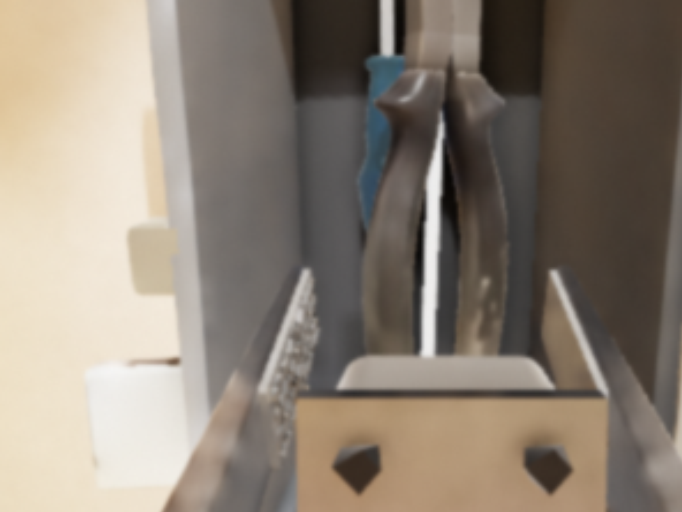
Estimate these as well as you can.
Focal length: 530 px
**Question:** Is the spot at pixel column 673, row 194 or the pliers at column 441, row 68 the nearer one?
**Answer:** The spot at pixel column 673, row 194.

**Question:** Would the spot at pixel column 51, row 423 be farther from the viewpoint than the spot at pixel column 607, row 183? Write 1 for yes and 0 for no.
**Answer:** 1

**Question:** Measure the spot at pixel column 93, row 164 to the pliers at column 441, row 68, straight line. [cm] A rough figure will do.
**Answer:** About 16 cm.

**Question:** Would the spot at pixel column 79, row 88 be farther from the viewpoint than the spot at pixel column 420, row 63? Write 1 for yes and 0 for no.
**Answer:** 1

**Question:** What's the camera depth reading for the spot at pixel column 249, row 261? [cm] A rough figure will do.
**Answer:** About 18 cm.

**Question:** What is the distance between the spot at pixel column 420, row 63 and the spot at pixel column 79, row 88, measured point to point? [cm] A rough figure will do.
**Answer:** About 15 cm.

